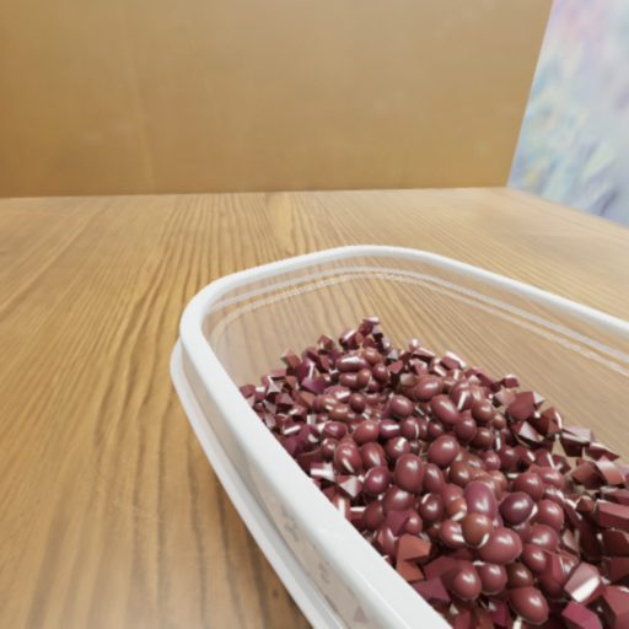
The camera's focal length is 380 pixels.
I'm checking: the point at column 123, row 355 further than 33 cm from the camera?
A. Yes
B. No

B

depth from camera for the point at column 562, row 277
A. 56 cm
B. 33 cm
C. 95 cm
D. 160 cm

B

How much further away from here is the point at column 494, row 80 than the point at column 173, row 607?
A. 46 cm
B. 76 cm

A

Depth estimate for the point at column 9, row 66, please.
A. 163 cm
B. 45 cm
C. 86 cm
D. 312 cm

B

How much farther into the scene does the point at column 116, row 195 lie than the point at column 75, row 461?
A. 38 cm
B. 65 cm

A

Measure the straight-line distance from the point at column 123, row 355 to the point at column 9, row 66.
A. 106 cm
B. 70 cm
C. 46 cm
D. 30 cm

C

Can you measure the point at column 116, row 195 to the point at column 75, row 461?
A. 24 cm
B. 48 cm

B

